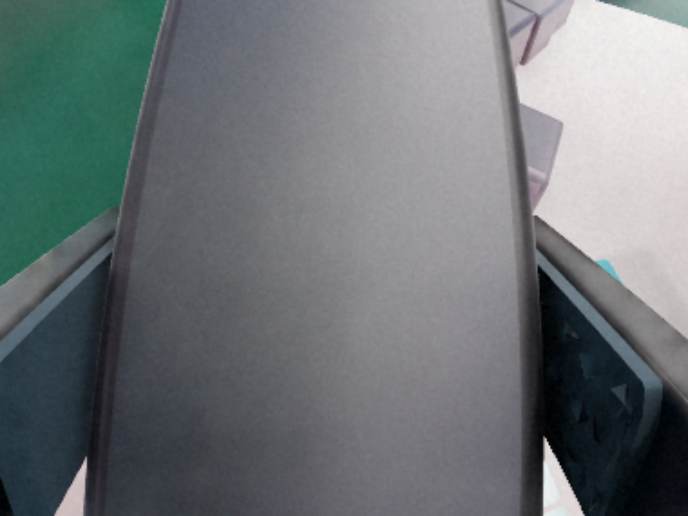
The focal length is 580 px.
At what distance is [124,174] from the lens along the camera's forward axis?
288 millimetres

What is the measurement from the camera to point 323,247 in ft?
0.223

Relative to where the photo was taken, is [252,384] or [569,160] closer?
[252,384]

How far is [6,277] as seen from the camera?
9.37 inches

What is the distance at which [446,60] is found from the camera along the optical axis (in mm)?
76

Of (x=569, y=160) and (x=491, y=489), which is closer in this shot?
(x=491, y=489)

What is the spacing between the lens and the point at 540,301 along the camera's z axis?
7.0 cm

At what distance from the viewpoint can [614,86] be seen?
39.7 centimetres

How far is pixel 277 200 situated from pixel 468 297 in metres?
0.025

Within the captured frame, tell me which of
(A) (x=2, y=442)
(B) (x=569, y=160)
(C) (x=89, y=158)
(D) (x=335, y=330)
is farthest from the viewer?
(B) (x=569, y=160)

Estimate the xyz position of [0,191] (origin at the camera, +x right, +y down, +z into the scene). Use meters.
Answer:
(-0.179, -0.032, 0.267)

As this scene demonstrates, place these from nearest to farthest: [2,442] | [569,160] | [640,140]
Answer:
[2,442] → [569,160] → [640,140]

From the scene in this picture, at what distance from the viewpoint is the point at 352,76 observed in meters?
0.075

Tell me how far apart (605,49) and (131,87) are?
37.3 cm

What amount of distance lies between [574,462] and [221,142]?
0.057 meters

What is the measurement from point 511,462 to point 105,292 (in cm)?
5.2

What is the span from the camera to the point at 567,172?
0.323 metres

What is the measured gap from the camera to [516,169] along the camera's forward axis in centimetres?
7.2

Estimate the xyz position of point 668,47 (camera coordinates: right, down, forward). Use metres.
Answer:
(0.309, -0.189, 0.466)

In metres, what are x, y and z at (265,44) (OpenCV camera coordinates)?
(-0.011, -0.030, 0.077)

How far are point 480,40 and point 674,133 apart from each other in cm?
37.4
